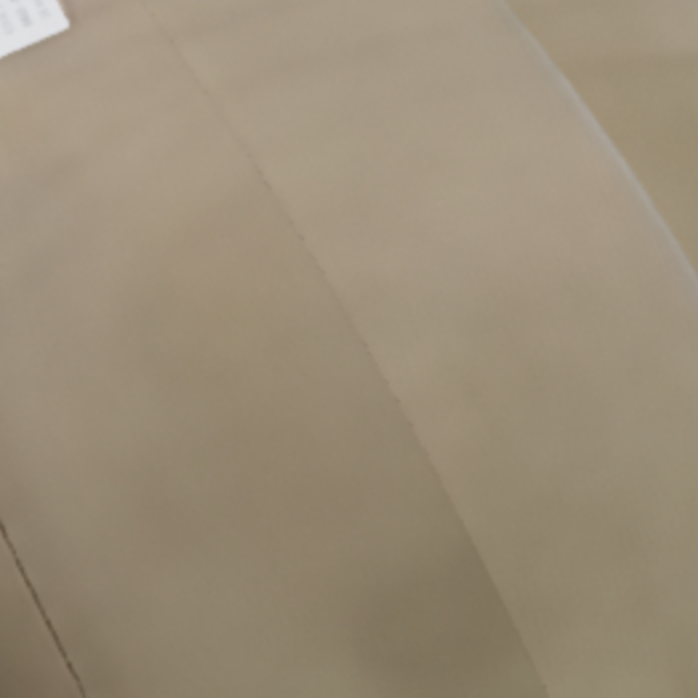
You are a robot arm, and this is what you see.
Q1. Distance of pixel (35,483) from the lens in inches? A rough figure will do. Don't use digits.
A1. Five inches.

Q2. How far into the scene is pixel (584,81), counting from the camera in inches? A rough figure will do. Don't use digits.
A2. Seven inches.

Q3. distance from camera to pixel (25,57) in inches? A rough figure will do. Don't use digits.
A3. Six inches.

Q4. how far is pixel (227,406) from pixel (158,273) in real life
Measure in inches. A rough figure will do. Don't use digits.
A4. One inch.

